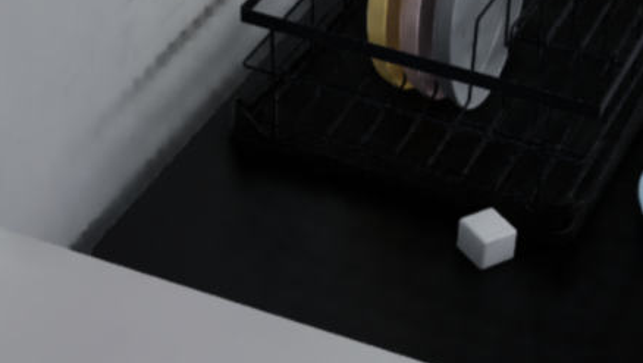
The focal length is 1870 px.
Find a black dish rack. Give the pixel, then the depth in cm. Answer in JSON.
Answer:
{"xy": [543, 110], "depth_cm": 154.3}

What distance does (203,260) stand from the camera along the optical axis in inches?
54.79

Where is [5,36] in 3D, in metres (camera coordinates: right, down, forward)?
(-0.219, -0.101, 1.309)

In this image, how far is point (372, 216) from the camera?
144.1cm

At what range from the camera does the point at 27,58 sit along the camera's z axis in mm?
1347

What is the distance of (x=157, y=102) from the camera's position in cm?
158.0

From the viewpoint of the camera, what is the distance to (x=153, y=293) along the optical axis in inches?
48.36

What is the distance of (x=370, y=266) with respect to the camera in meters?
1.393

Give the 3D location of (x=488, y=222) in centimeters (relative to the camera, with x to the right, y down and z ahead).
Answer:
(12.5, 3.1, 139.4)

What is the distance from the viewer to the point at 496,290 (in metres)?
1.376

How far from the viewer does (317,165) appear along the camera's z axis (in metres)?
1.476
